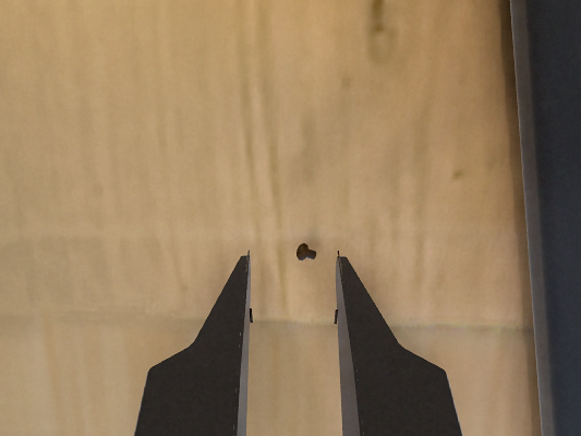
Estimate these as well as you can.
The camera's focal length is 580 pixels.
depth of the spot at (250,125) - 11.5 cm.
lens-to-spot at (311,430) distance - 13.8 cm.
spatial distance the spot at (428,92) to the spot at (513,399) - 7.5 cm.
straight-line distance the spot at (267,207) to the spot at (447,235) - 3.9 cm.
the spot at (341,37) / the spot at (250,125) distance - 2.5 cm.
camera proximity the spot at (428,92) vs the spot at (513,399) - The spot at (428,92).
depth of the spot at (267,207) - 12.1 cm.
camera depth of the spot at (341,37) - 11.1 cm.
